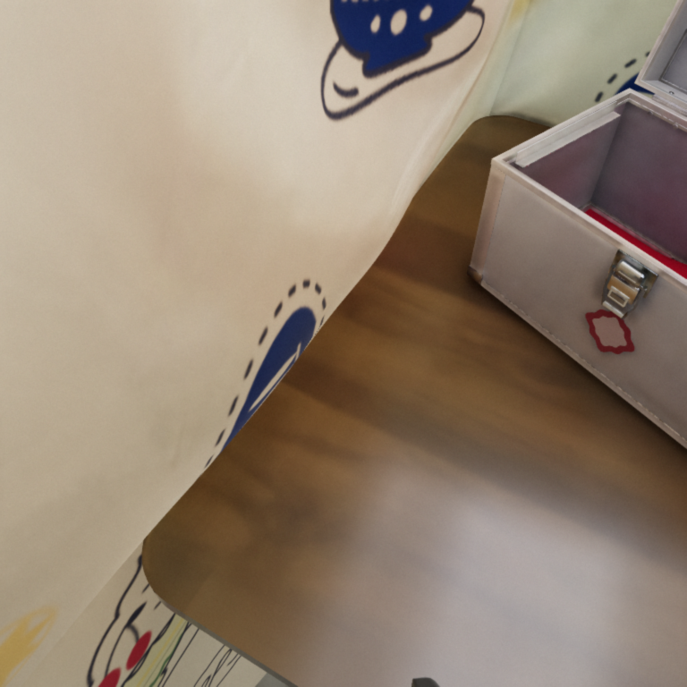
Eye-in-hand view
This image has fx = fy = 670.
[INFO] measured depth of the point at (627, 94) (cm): 53.1
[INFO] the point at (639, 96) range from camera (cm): 52.9
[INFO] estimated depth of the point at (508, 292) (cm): 53.3
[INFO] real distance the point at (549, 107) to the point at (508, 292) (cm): 27.9
